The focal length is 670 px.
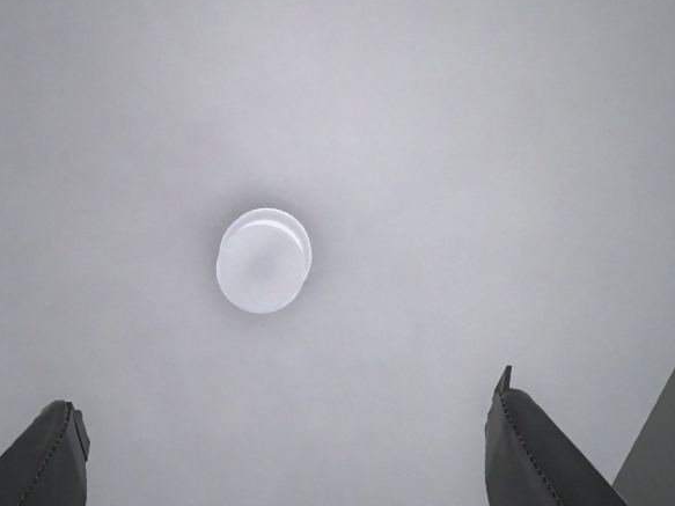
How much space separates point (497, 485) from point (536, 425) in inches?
0.54

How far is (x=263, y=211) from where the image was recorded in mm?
135

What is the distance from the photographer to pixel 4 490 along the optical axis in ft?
0.250

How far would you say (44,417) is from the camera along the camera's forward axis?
0.090m

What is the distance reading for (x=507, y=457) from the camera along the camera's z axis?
92 millimetres

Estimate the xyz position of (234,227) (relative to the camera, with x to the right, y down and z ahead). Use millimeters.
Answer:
(-21, -5, 134)

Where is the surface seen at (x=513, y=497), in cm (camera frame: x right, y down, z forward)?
(2.3, 3.2, 9.0)

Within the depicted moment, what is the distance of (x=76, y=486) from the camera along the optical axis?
0.094 metres

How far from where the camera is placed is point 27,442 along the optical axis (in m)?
0.085

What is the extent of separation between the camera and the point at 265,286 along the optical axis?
0.367 feet

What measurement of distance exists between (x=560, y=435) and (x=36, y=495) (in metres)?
0.065

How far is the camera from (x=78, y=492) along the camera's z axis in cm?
9.5

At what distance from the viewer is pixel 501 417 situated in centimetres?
9.4

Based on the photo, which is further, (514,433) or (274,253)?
(274,253)

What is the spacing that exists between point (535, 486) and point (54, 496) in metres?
0.060

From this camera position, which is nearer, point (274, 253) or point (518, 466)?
point (518, 466)

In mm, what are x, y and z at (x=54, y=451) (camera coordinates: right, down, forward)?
(-36, 25, 85)

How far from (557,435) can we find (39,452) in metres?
0.066

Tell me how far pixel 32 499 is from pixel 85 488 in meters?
0.021

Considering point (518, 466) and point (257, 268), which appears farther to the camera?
point (257, 268)
